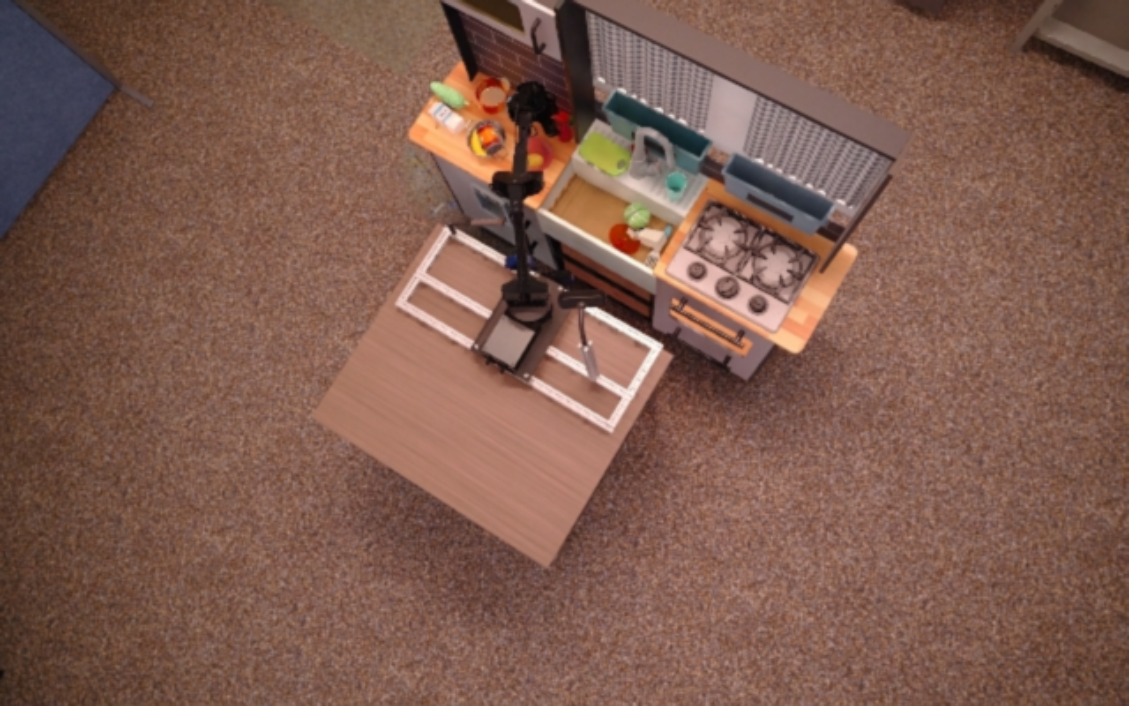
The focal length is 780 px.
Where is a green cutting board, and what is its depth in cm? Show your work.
Pixel: (595, 149)
Edge pixels: (584, 141), (627, 169)
Size in pixels = √((627 − 584)² + (169 − 141)²) = 51 px
Actual size ≈ 12.9 cm
Distance = focal length × actual size ÷ size in pixels = 780 × 12.9 ÷ 51 = 197.3 cm
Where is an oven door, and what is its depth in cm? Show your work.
Pixel: (704, 325)
Edge pixels: (654, 303), (760, 362)
Size in pixels = √((760 − 654)² + (362 − 303)²) = 121 px
Actual size ≈ 31.4 cm
Distance = focal length × actual size ÷ size in pixels = 780 × 31.4 ÷ 121 = 202.4 cm
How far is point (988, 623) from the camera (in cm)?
210.5
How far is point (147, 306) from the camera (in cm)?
253.3
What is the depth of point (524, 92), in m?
1.698
